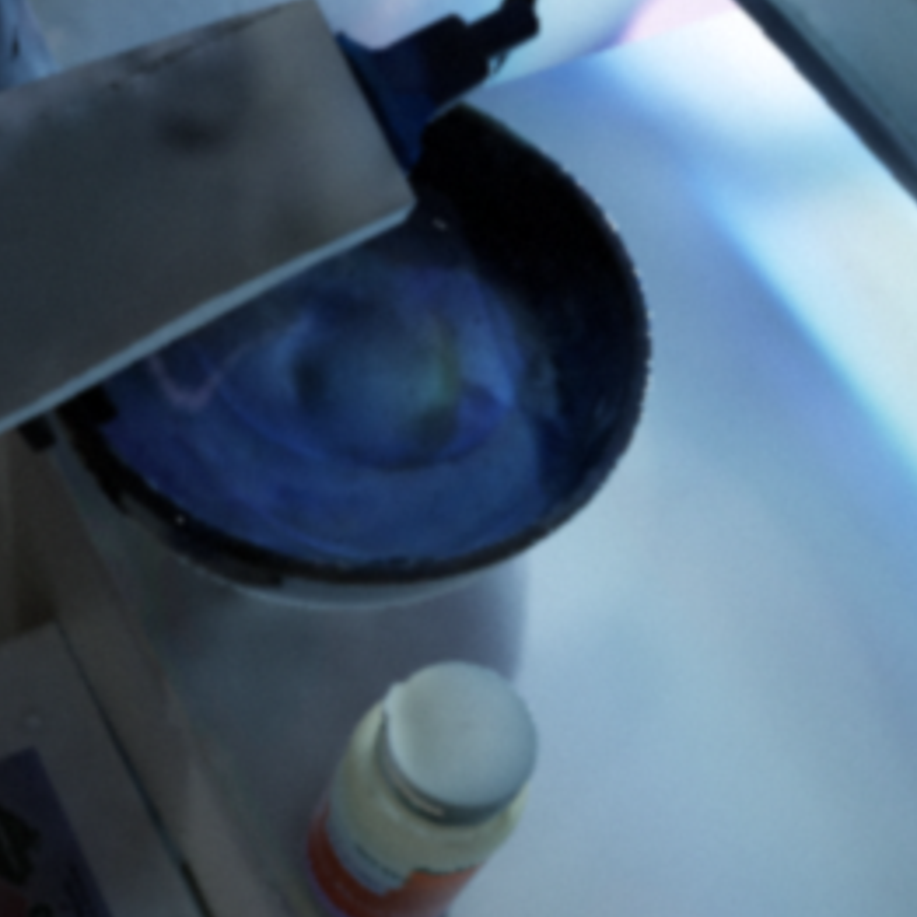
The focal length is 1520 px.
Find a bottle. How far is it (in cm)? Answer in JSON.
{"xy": [397, 876], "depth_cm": 40.9}
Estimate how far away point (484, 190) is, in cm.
51.1
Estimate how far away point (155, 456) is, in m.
0.46
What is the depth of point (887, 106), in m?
0.60
